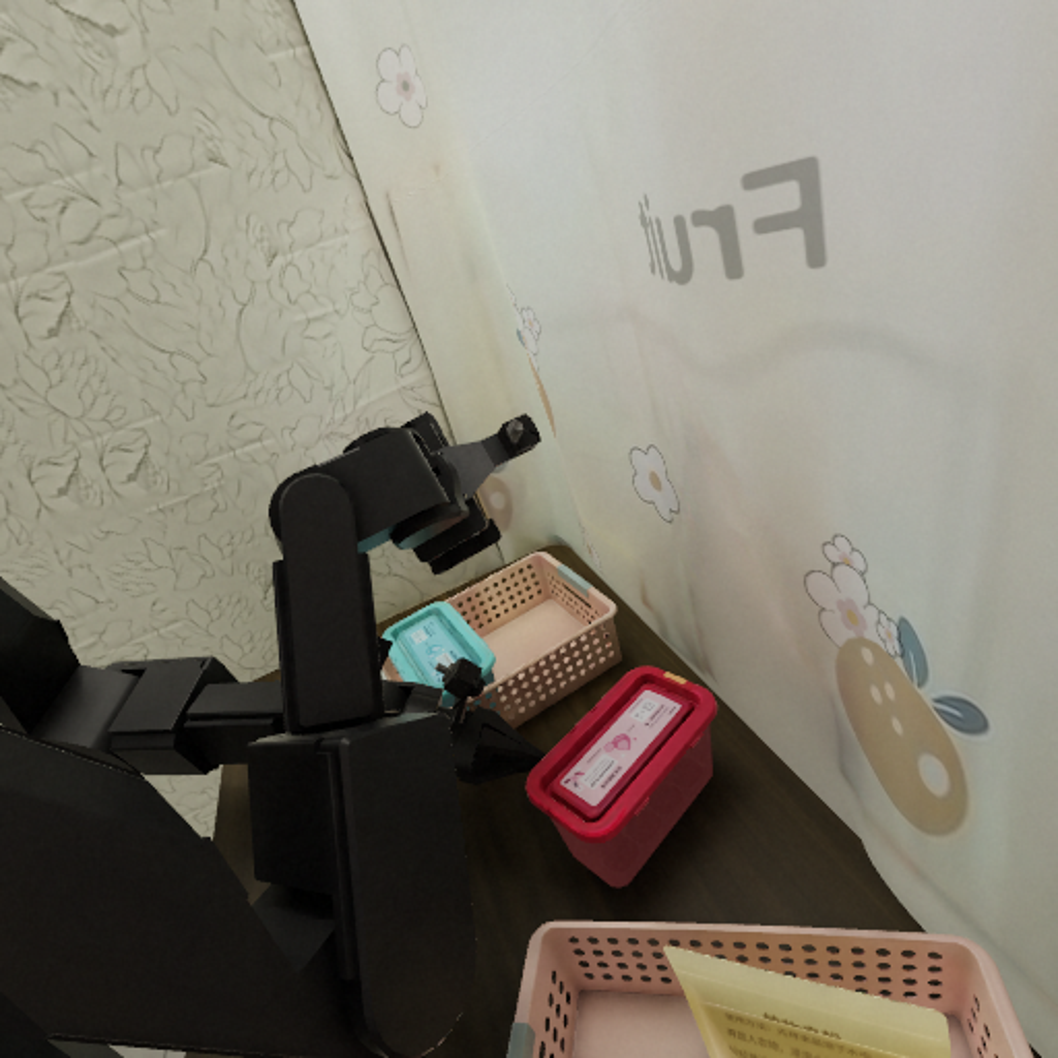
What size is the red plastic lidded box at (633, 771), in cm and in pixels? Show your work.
Physical size ≈ 18.8 cm
Edge pixels: (564, 841), (711, 694)
Size in pixels = √((711 − 564)² + (841 − 694)²) = 208 px
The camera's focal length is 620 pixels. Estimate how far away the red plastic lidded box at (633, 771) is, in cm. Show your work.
Distance = focal length × physical size / size in pixels = 620 × 18.8 / 208 = 56.0 cm
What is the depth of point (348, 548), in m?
0.38
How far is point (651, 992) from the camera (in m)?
0.48
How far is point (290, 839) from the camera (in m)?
0.34
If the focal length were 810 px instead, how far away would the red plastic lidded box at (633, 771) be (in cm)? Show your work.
Distance = focal length × physical size / size in pixels = 810 × 18.8 / 208 = 73.2 cm
